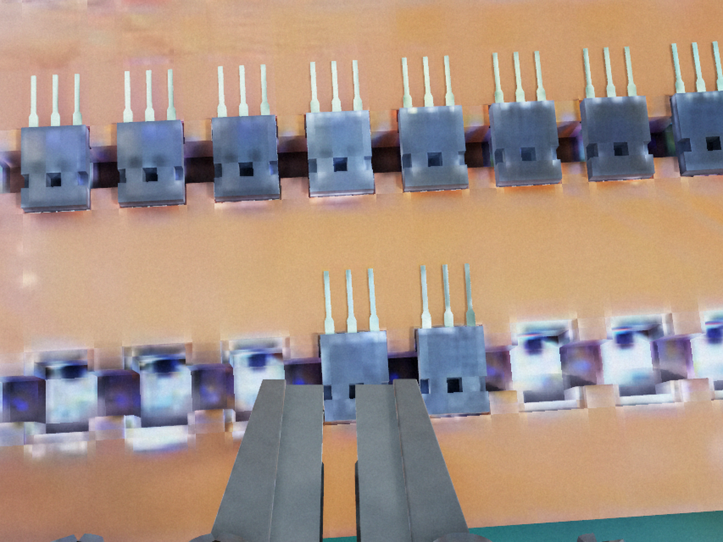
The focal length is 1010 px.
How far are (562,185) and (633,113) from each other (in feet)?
0.09

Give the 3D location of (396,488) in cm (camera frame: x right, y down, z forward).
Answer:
(0.6, 3.5, 16.5)

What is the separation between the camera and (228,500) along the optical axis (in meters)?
0.16

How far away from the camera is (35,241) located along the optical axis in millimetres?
246

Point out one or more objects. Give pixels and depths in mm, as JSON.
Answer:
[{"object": "transistor", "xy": [53, 166], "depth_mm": 246}]

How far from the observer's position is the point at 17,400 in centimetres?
25.1

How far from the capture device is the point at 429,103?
0.844 ft

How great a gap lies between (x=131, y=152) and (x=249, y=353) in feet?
0.19

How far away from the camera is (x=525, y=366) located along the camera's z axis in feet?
0.85

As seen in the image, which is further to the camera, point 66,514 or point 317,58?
point 317,58

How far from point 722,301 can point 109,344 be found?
0.495ft

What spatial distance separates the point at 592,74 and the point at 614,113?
0.043 ft

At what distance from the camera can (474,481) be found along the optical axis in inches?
9.44

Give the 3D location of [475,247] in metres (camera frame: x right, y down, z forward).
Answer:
(0.028, -0.006, 0.251)

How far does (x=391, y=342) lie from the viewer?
245mm

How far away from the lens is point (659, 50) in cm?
26.4
